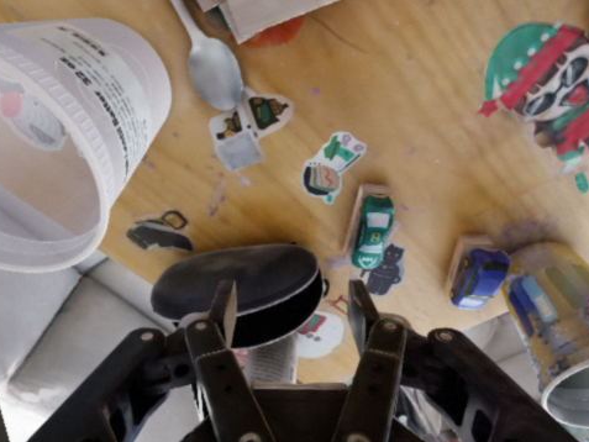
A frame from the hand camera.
**Judging by depth only, is the blue toy car at pixel x=487, y=279 nearer to the viewer than the spoon at pixel x=213, y=77? Yes or no?**
No

**Judging by depth only, is the spot at x=557, y=194 nearer to the viewer than the clear plastic container at pixel x=31, y=146? Yes or no?**
No

**Judging by depth only, is the spot at x=77, y=431 nearer to the viewer than the spot at x=180, y=132? Yes or no?**
Yes

**Judging by depth only, is the spot at x=413, y=371 nearer to the viewer than the green toy car at pixel x=372, y=222? Yes or no?**
Yes

**Judging by depth only, is the wooden block at pixel x=379, y=190 nearer to the viewer than the spot at x=326, y=371? Yes or no?**
Yes

**the camera and the spot at x=305, y=116 less than 10 centimeters apart? Yes or no?**
No

